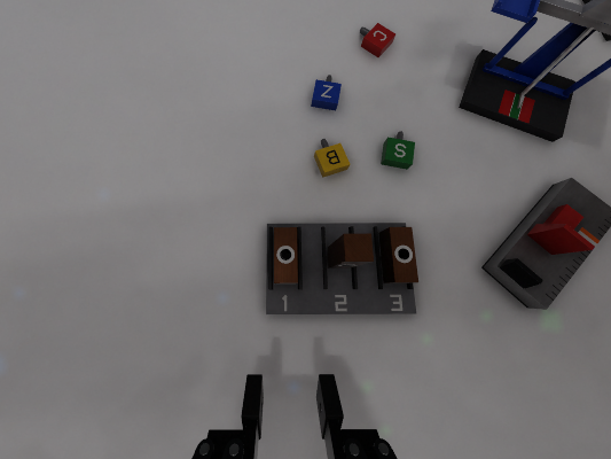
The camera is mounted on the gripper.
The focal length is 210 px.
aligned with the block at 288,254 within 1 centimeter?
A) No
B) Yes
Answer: A
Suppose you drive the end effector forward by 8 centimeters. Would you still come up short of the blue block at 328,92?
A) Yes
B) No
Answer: A
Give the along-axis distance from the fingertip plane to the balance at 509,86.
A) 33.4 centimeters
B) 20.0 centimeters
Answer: B
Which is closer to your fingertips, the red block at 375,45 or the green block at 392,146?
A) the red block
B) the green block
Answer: B
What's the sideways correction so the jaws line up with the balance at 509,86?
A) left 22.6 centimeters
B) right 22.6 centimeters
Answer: B
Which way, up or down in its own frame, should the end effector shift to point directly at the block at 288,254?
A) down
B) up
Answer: B
